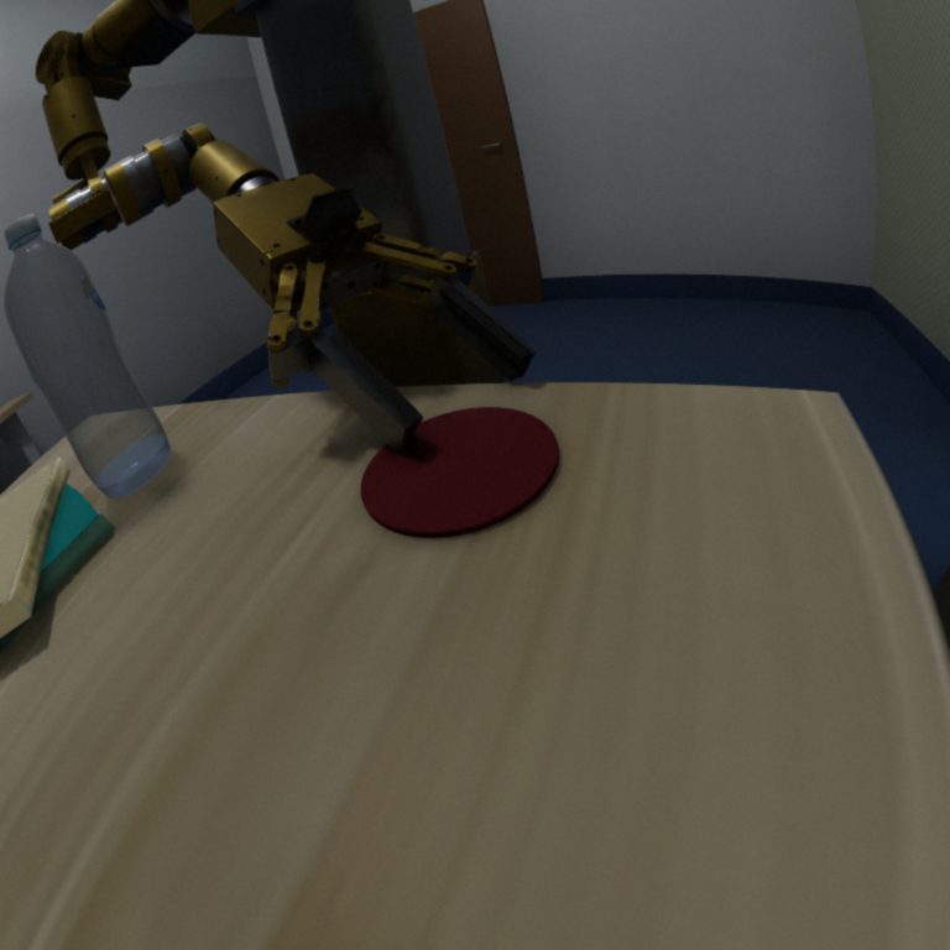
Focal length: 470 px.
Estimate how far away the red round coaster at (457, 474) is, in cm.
20.6
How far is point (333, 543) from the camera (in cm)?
18.7
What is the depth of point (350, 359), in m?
0.219
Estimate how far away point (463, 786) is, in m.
0.100
